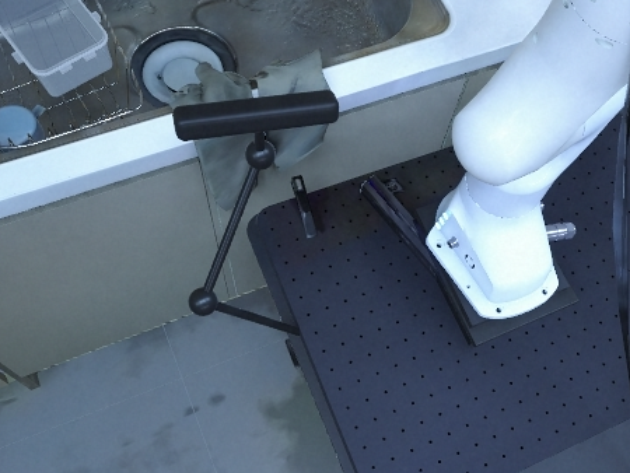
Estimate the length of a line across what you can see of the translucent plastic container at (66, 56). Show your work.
Real size: about 13.9 cm
Opposite edges: (12, 56), (82, 3)
Apparent size = sqrt((82 - 12)^2 + (56 - 3)^2) = 88 px
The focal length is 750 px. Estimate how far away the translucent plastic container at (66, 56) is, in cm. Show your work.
Distance from the camera = focal length * real size / apparent size = 750 * 13.9 / 88 = 118.5 cm
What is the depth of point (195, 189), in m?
1.23
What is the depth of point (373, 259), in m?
1.17
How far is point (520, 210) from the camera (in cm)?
100.0
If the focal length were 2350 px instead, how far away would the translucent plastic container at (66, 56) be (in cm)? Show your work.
Distance from the camera = focal length * real size / apparent size = 2350 * 13.9 / 88 = 371.2 cm
